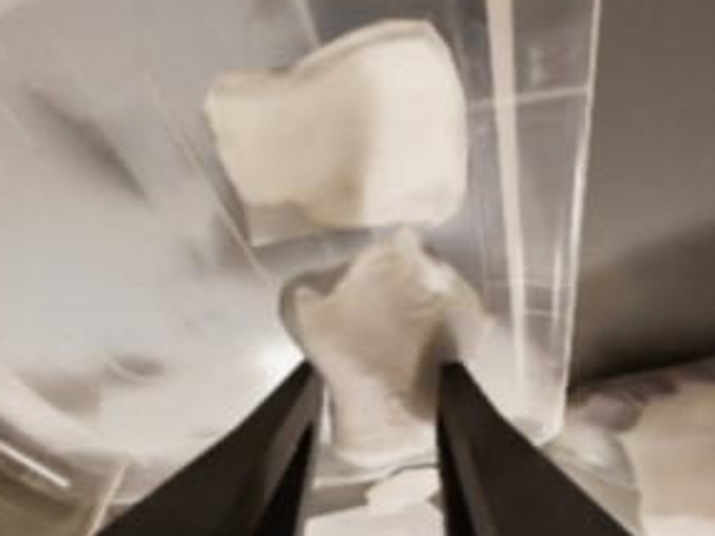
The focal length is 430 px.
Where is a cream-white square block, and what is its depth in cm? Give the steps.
Location: (310, 170)
Opposite edges: (229, 180), (465, 104)
Size in the image = √((465 - 229)² + (180 - 104)²) = 248 px
True size ≈ 6.9 cm
Depth = focal length × true size / size in the image = 430 × 6.9 / 248 = 12.0 cm
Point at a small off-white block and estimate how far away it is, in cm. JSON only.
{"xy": [384, 317], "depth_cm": 8.6}
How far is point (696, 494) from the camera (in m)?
0.176
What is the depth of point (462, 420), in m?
0.070
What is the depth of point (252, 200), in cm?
12.6
